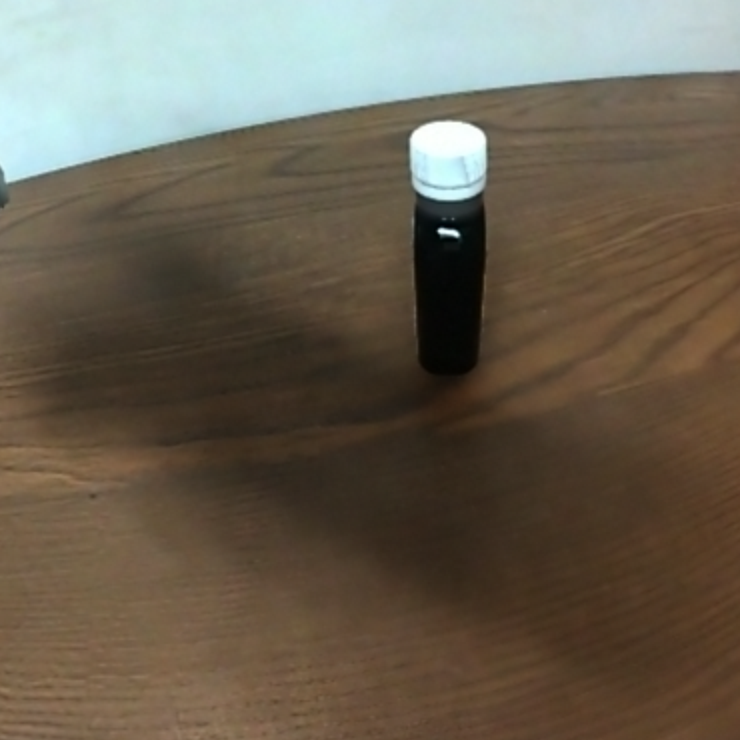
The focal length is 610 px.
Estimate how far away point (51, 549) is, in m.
0.236
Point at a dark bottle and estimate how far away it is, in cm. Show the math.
Position in the image: (439, 299)
Edges: (414, 282), (485, 282)
Span in pixels = 485 - 414 = 71 px
Actual span ~ 2.9 cm
Depth = focal length * actual span / span in pixels = 610 * 2.9 / 71 = 24.9 cm
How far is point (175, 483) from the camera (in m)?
0.257
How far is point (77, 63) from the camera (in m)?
0.468
